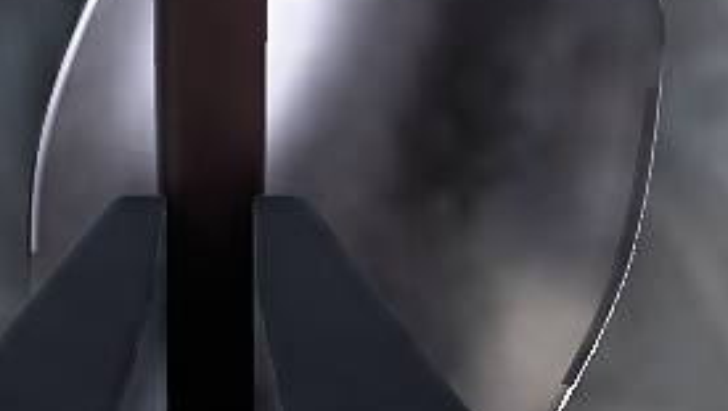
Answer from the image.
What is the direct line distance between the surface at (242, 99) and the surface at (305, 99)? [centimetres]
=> around 2.5 centimeters
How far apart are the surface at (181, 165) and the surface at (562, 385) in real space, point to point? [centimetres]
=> around 3.7 centimeters
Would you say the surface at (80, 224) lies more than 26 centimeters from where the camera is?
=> nope
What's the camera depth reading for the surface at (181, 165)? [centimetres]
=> around 10.0 centimeters
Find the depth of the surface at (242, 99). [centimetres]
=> around 10.0 centimeters
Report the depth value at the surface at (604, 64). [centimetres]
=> around 12.3 centimeters
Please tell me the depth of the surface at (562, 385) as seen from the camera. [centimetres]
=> around 12.5 centimeters
